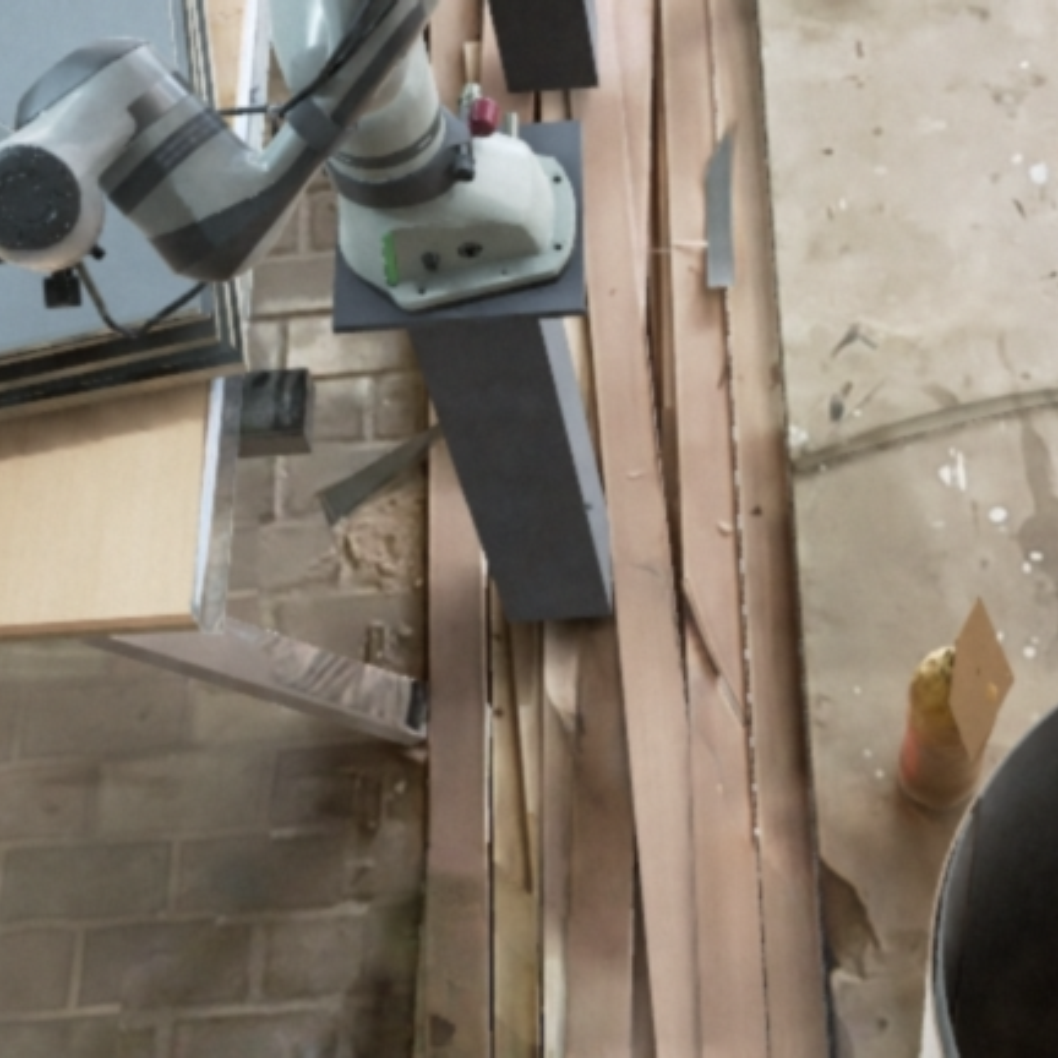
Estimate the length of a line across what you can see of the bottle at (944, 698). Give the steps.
Physical span ~ 9.6 cm
Opposite edges: (909, 686), (996, 716)
Span in pixels = sqrt((996 - 909)**2 + (716 - 686)**2) = 92 px
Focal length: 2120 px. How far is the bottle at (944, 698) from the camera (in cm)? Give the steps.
Distance = focal length * physical span / span in pixels = 2120 * 9.6 / 92 = 221.2 cm
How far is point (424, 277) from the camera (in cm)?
197.2
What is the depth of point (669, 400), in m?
2.82
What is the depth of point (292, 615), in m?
2.71
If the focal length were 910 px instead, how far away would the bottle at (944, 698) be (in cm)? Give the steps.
Distance = focal length * physical span / span in pixels = 910 * 9.6 / 92 = 95.0 cm
